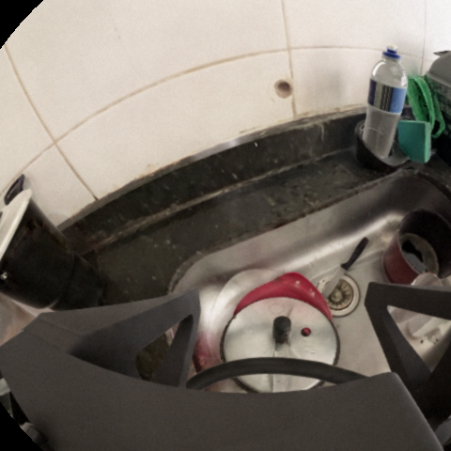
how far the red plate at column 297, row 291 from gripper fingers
31.4 centimetres.
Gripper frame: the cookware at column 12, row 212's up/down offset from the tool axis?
Up: 4.4 centimetres.
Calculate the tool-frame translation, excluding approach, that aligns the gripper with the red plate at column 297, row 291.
Right: 7.3 centimetres, down: 15.3 centimetres.
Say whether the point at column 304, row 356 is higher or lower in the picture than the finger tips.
Lower.
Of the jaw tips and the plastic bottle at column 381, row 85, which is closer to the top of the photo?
The plastic bottle at column 381, row 85.
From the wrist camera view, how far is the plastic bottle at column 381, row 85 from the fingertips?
31.4 centimetres.
